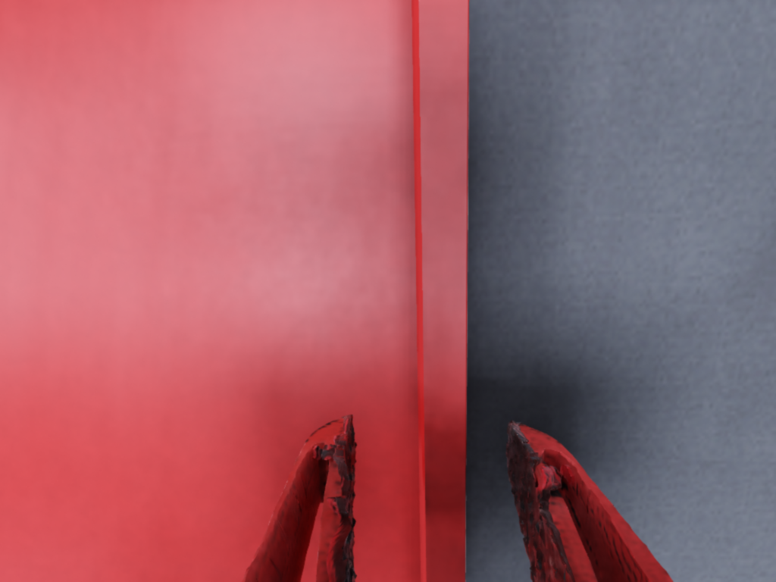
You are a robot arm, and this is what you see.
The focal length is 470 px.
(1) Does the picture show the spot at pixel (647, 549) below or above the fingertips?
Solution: Below.
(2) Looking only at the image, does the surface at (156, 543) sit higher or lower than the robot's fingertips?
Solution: Lower.
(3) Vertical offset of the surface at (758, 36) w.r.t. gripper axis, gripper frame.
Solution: Up by 8.1 centimetres.
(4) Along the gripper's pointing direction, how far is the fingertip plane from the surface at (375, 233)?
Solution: ~3.5 centimetres.
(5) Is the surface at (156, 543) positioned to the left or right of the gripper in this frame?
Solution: Left.
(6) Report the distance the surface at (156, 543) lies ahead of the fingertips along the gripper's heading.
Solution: ~2.1 centimetres.
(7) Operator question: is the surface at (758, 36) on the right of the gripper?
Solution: Yep.
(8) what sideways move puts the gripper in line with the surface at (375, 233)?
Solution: Left by 1.3 centimetres.
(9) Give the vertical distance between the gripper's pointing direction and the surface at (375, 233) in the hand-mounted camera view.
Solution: Up by 3.7 centimetres.
